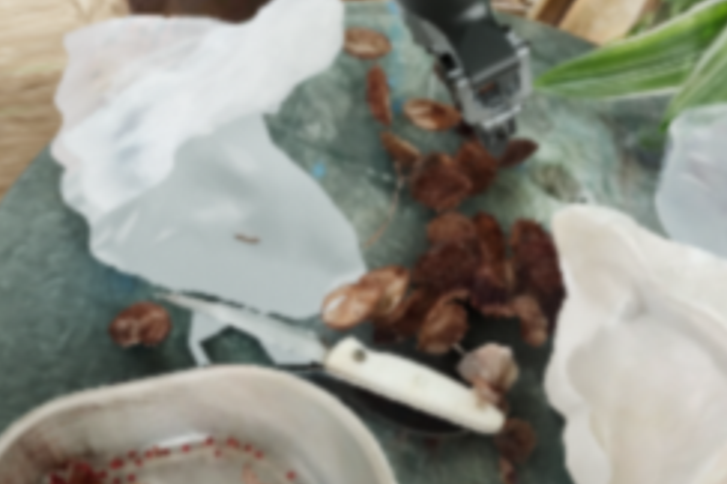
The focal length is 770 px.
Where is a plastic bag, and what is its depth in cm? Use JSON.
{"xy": [183, 85], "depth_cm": 46.4}
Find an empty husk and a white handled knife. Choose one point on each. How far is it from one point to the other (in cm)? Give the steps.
Empty husk: at (360, 294), depth ≈ 49.3 cm
White handled knife: at (354, 360), depth ≈ 46.3 cm
Gap in the image plane ≈ 3.9 cm
Depth gap = 49.3 − 46.3 = 3.0 cm
Straight-line distance = √(gap in the image plane² + depth gap²) = √(3.9² + 3.0²) = 4.9 cm
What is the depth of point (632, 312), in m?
0.522
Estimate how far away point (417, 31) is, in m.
0.382
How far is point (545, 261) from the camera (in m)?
0.515
